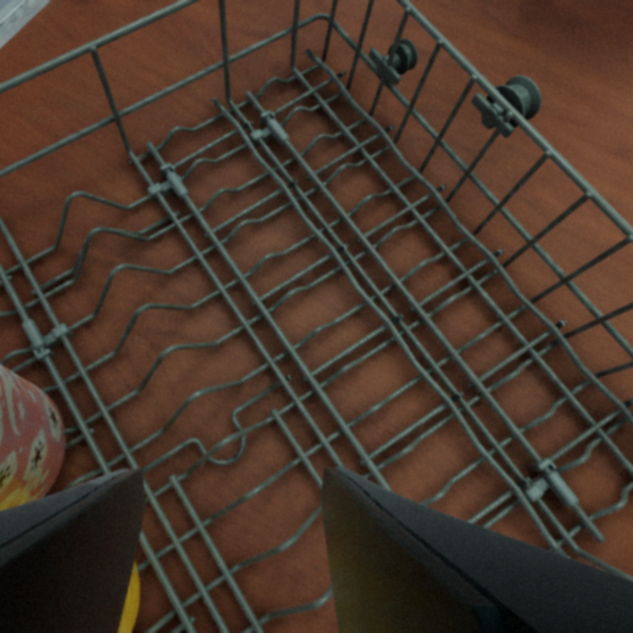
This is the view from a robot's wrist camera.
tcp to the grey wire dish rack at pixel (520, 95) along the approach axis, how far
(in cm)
~20.1cm
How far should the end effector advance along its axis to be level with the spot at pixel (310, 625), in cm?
~6.4cm
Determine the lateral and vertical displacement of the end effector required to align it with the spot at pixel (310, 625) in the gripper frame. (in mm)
Right 39mm, down 192mm
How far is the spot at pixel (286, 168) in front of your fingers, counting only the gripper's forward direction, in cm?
~28.4cm
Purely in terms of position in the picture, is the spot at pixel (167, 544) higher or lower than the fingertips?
Lower
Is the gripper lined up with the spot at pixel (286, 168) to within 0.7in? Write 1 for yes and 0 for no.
0
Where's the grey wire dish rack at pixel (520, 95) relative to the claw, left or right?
Right
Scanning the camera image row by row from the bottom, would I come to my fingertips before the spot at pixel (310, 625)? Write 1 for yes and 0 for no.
0
